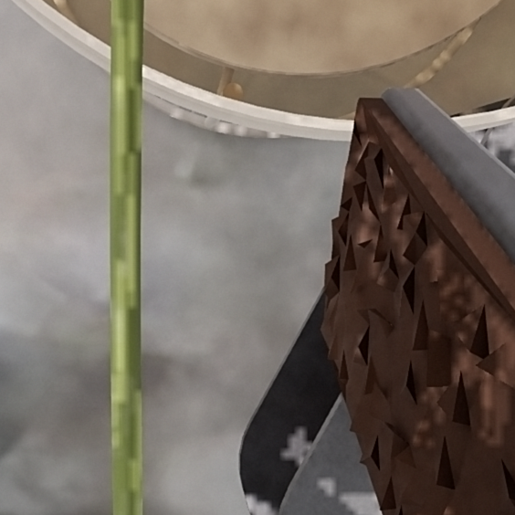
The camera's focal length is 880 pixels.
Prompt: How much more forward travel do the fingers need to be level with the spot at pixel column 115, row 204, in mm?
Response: 29 millimetres

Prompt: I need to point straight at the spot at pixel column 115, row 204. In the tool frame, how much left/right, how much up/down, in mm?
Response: 3 millimetres to the left; 12 millimetres down

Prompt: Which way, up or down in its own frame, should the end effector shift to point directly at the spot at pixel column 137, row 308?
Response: Down

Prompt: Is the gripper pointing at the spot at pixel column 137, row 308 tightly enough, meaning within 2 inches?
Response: Yes

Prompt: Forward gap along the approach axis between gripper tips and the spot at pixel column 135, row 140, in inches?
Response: 1.3 inches

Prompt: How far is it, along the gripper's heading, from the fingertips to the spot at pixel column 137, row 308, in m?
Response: 0.025 metres

